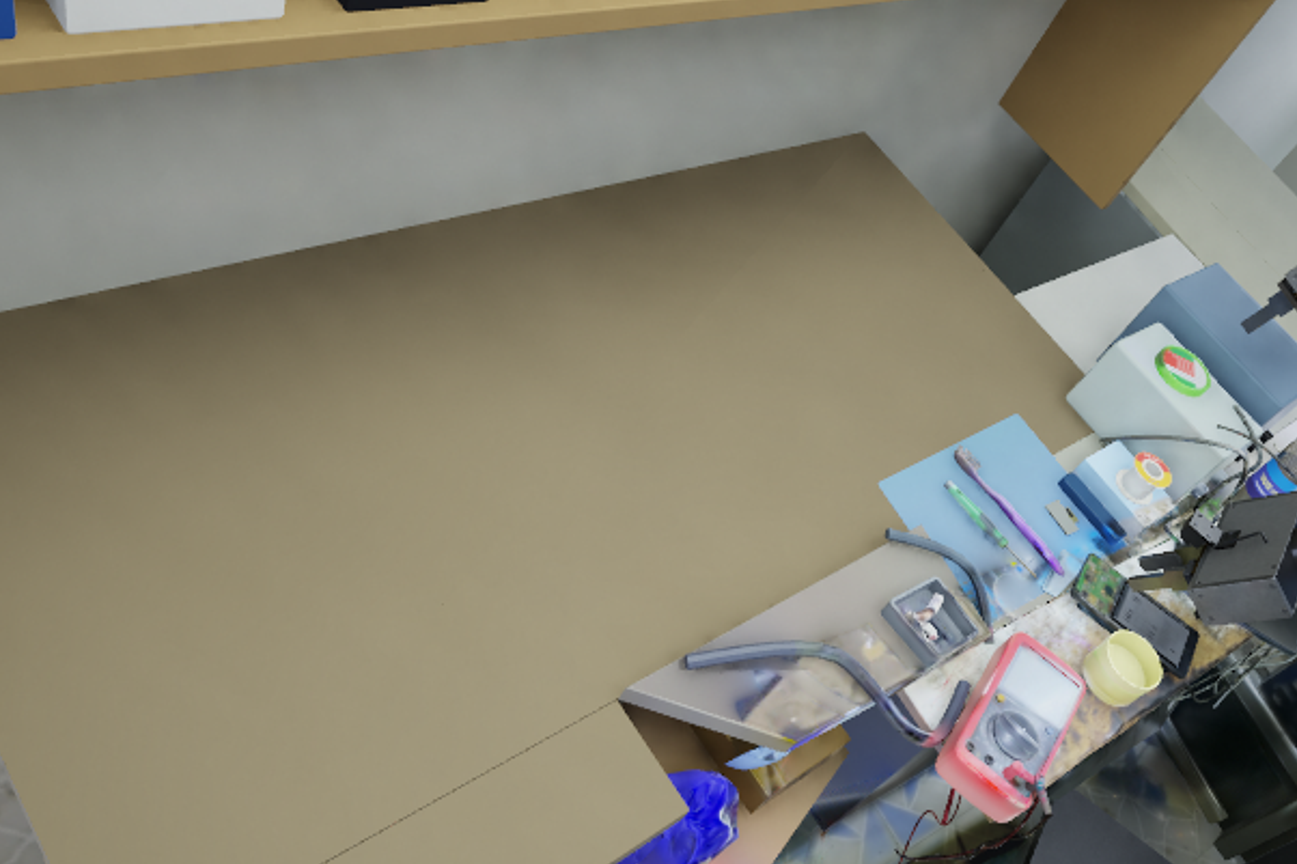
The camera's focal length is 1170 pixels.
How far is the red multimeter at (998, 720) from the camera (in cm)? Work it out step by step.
Actual size ≈ 9.0 cm
Endpoints: (967, 704), (1056, 751)
Apparent size = √((1056 − 967)² + (751 − 704)²) = 101 px
Distance = focal length × actual size / apparent size = 1170 × 9.0 / 101 = 104.3 cm
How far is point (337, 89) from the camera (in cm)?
100.5
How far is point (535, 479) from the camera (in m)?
1.079
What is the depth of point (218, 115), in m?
0.951
